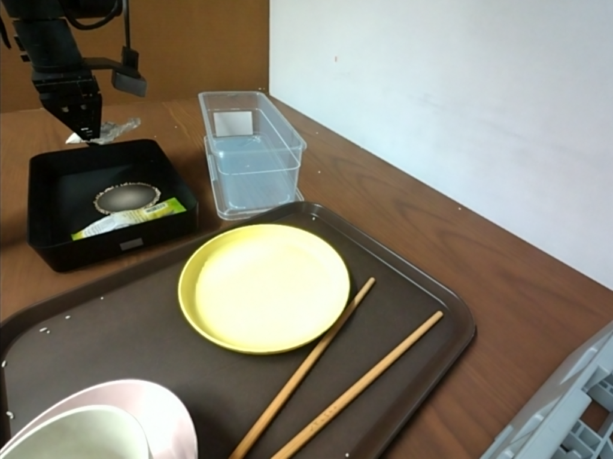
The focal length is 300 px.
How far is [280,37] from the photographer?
888 mm

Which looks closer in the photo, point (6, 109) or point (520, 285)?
point (520, 285)

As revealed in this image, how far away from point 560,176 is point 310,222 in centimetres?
34.9

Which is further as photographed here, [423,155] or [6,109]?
[6,109]

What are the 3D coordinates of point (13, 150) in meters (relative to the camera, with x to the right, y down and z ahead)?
(-0.567, -0.152, 0.580)

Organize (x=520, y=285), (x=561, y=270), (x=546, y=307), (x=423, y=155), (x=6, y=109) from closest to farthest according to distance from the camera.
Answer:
1. (x=546, y=307)
2. (x=520, y=285)
3. (x=561, y=270)
4. (x=423, y=155)
5. (x=6, y=109)

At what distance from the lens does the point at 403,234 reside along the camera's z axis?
459 millimetres

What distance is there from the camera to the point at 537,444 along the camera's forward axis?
15.5cm

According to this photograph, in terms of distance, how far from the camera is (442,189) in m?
0.569

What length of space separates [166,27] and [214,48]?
130 mm

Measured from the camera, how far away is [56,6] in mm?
359

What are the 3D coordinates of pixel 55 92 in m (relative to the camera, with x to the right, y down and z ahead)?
(-0.335, -0.183, 0.400)

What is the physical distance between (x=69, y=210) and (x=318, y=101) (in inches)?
24.67

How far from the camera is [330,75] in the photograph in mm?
748

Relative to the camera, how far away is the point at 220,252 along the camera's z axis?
38.3cm

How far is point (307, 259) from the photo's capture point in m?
0.389

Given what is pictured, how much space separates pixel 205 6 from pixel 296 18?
0.251m
